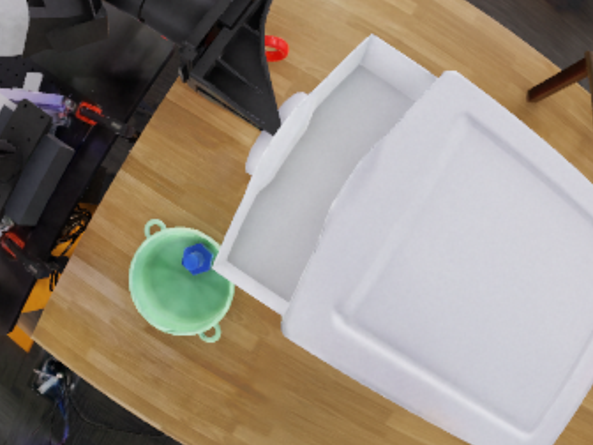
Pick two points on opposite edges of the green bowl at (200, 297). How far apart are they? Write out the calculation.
Physical size ≈ 15.7 cm
Opposite edges: (164, 331), (198, 231)
Size in pixels = √((198 - 164)² + (331 - 231)²) = 106 px
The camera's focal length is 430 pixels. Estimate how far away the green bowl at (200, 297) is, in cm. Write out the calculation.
Distance = focal length × physical size / size in pixels = 430 × 15.7 / 106 = 63.7 cm
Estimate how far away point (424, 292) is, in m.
0.339
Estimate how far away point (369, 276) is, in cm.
33.9
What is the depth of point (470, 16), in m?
0.669
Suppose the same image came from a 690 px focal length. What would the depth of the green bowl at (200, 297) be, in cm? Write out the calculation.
Distance = focal length × physical size / size in pixels = 690 × 15.7 / 106 = 102.2 cm
